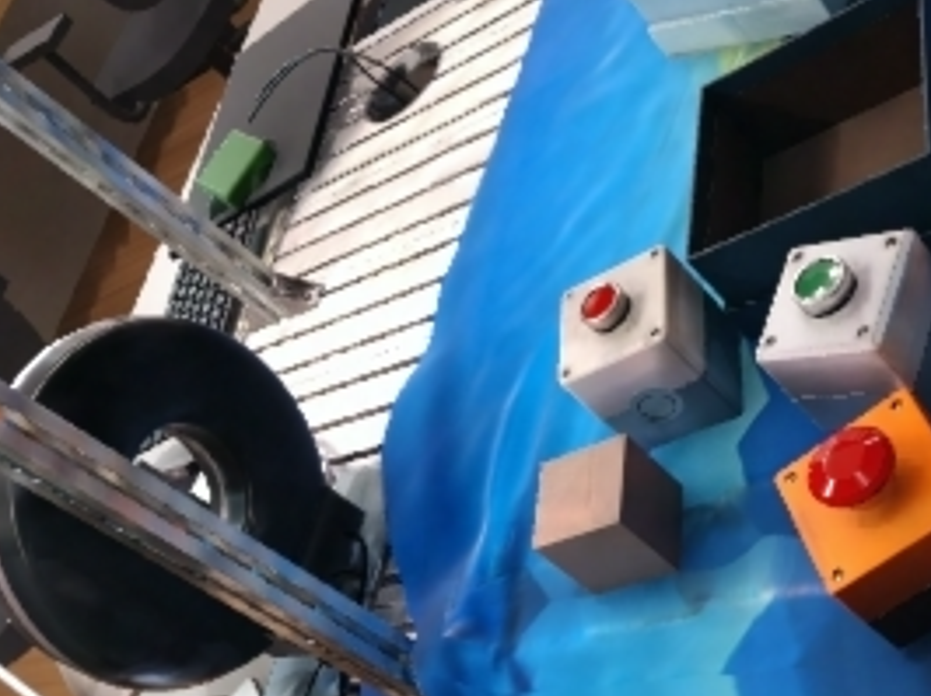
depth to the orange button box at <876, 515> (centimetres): 57
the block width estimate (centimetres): 8
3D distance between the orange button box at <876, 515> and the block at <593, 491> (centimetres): 18
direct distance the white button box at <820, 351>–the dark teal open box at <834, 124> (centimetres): 25
